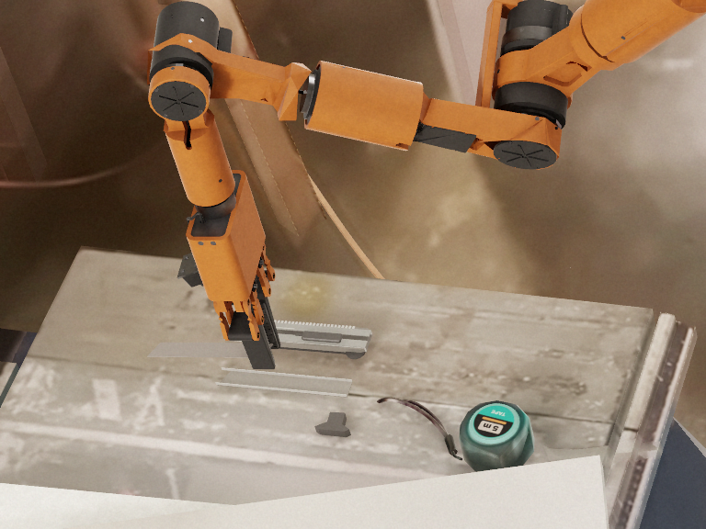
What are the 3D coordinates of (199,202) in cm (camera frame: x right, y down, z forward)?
(-13.3, -5.3, 237.1)

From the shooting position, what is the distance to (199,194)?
2362 mm

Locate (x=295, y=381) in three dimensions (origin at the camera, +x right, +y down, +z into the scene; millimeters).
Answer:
(-55, 113, 2652)

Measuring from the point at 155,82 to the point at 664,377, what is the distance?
1.991 ft

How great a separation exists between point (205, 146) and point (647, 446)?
0.526m

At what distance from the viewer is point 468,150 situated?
237.7 centimetres

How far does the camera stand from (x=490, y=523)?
2420mm

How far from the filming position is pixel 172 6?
92.28 inches

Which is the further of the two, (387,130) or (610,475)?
(610,475)

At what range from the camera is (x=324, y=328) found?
267.2 cm

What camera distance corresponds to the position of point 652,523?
8.402 feet

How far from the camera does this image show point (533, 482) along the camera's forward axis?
2442mm

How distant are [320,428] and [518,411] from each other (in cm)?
19.8

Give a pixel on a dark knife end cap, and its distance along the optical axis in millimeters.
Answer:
(332, 429), 2591 millimeters

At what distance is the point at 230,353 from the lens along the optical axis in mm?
2547

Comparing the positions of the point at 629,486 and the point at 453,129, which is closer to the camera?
the point at 453,129

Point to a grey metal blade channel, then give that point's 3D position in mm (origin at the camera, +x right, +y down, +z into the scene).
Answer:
(307,387), at (-44, 118, 2644)

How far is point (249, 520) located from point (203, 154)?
14.08 inches
